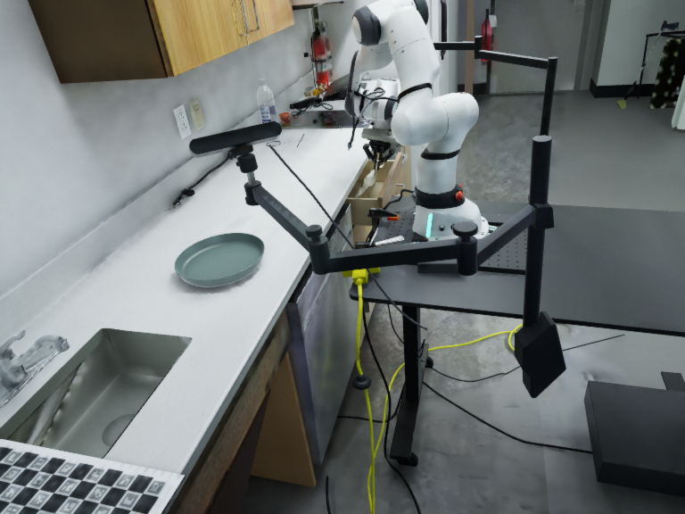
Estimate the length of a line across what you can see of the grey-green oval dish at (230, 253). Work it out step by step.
Physical size ≈ 25.0 cm
Opposite edges: (175, 271), (264, 249)
Size in the image = sqrt((264 - 175)^2 + (271 - 249)^2) = 92 px
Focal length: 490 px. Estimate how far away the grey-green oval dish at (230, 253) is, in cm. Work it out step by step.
Depth = focal length * physical size / size in the image = 490 * 25.0 / 92 = 133.2 cm
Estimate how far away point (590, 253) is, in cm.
139.8
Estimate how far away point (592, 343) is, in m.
2.164
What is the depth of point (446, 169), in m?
1.327
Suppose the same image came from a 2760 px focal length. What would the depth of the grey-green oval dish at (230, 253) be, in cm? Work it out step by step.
Depth = focal length * physical size / size in the image = 2760 * 25.0 / 92 = 750.0 cm
